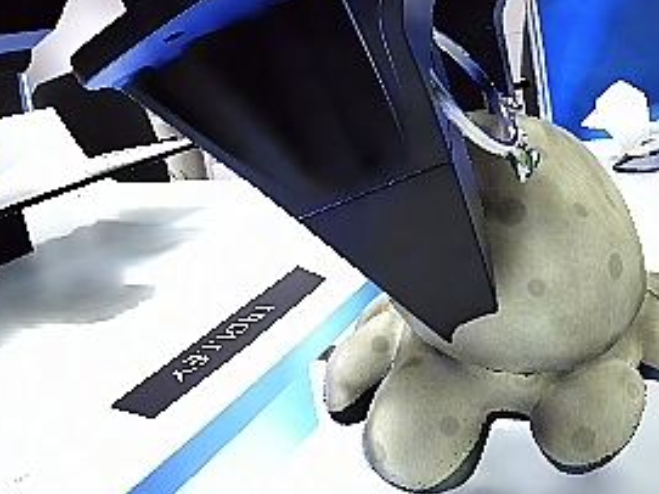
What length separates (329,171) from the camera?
98 millimetres

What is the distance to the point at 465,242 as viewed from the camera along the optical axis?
0.320 feet

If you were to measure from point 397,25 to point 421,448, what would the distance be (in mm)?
72

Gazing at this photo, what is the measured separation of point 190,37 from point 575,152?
74mm

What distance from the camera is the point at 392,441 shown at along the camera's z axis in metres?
0.11

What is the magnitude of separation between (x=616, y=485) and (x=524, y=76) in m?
1.89

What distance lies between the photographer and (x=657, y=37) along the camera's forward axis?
21.30 inches

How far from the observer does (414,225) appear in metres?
0.10

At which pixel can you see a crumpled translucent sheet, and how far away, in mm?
(631, 122), 466 mm

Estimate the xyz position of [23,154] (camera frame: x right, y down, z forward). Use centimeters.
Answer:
(-41.8, -11.9, 79.4)

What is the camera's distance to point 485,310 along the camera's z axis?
105 mm

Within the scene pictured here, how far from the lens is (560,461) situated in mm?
101

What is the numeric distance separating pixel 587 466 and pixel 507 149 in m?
0.06

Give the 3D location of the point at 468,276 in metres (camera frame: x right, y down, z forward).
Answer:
(0.022, 0.005, 0.101)

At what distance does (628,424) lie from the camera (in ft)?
0.33
